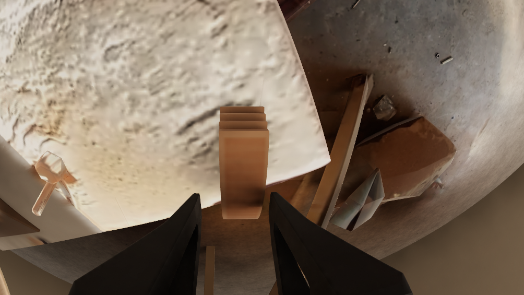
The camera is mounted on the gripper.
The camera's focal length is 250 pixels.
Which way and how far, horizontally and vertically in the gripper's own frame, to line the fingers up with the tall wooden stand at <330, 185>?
Right: 0.202 metres, then down: 0.222 metres.
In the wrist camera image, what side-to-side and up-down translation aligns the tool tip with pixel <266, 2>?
Right: 0.013 metres, then up: 0.089 metres.
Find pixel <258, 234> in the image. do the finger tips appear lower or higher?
Higher.
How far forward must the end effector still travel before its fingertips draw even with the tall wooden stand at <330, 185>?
Around 0.285 metres.
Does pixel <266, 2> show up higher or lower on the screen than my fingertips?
Higher.
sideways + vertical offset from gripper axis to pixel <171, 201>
Left: 0.045 metres, then down: 0.039 metres.
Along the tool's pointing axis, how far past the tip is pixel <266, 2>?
Around 0.016 metres.
